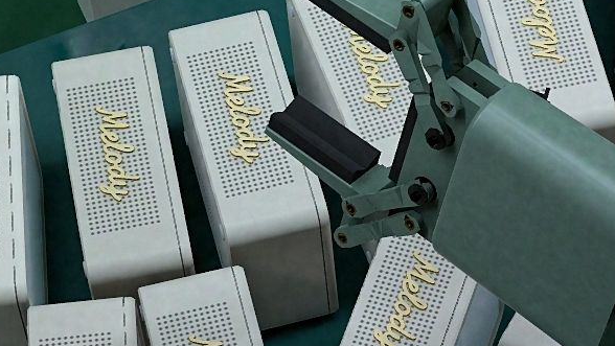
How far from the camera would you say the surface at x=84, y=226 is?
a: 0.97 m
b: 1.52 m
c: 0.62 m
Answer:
b
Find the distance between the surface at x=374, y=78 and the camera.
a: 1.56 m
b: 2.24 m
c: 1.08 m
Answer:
a
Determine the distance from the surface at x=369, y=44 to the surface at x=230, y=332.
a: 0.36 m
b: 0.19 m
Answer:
b
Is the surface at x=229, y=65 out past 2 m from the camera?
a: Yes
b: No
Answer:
b
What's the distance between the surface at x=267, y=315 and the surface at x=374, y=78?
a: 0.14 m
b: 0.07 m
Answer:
a
